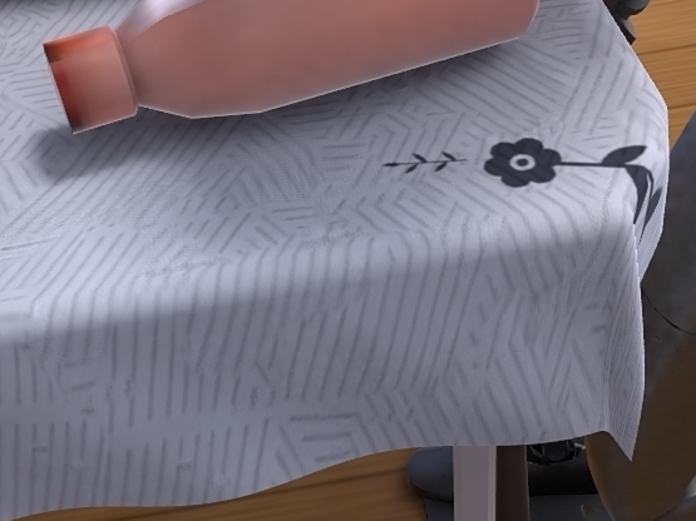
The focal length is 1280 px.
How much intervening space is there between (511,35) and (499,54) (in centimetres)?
1.5

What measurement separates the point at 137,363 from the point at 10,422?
51 mm

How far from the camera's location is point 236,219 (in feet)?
1.456

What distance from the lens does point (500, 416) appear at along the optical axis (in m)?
0.483

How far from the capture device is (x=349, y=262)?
1.404ft

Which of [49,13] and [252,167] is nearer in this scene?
[252,167]

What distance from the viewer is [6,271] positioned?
0.433 m

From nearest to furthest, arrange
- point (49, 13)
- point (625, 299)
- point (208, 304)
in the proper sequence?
point (208, 304) → point (625, 299) → point (49, 13)

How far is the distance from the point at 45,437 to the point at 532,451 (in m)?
0.827

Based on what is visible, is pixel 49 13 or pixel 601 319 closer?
pixel 601 319

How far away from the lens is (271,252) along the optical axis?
43.1 cm

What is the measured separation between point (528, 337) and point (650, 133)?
8.3 cm

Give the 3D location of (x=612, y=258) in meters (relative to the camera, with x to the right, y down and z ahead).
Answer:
(0.090, 0.000, 0.445)

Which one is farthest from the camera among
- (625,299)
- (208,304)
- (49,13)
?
(49,13)

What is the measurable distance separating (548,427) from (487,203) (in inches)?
3.99

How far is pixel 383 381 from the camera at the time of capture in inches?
18.26

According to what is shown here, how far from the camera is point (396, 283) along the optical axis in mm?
434

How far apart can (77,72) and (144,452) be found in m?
0.139

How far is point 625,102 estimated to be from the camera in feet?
1.556

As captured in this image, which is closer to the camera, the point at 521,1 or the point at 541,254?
the point at 541,254

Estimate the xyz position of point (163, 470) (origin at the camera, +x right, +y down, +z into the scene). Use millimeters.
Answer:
(-68, 78, 471)

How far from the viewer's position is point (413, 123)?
0.475 m

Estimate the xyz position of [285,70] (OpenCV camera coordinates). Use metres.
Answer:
(-0.022, -0.067, 0.454)
